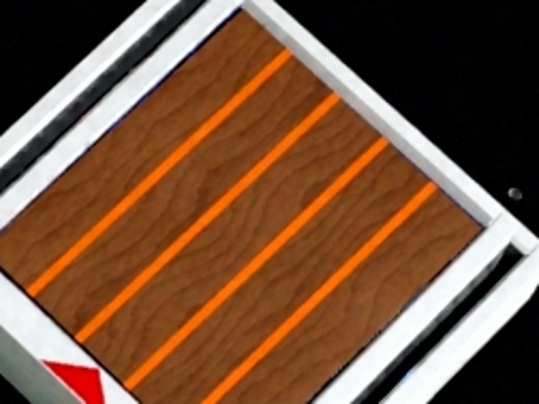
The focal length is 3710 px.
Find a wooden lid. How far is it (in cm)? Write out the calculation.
Location: (262, 231)
Endpoints: (103, 368), (358, 113)
Span in pixels = √((358 − 103)² + (368 − 113)²) = 361 px
Real span ≈ 13.2 cm
Depth = focal length × real span ÷ span in pixels = 3710 × 13.2 ÷ 361 = 135.7 cm
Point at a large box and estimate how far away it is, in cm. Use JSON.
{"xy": [97, 95], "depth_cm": 133.2}
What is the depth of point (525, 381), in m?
1.32
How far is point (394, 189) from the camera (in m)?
1.30
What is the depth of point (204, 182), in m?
1.29
